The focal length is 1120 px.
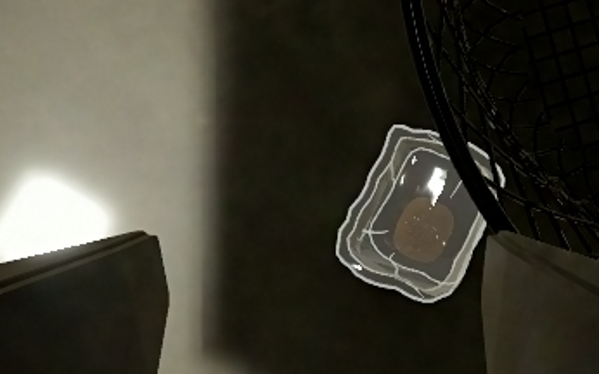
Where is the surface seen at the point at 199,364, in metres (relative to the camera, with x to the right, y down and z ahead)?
(-0.024, 0.043, 0.276)

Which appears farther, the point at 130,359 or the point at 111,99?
the point at 111,99

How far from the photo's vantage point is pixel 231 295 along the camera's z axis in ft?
0.905

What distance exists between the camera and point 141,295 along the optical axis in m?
0.119

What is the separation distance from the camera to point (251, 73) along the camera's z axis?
273mm

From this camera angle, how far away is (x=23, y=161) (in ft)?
0.889

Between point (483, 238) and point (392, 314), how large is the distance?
0.098 feet

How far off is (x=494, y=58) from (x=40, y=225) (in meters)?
0.118

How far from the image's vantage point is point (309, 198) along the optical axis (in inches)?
10.86

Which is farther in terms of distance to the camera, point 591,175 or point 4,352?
point 591,175

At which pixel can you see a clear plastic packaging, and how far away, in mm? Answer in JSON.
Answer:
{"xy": [386, 225], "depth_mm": 260}

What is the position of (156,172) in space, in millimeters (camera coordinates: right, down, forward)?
(-34, -4, 273)

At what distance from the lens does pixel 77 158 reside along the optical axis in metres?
0.272

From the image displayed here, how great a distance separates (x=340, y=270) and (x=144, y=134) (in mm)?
58

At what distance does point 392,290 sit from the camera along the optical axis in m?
0.279

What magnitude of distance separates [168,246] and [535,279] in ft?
0.622

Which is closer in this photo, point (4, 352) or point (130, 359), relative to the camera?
point (4, 352)

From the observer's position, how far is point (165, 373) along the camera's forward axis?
276 mm
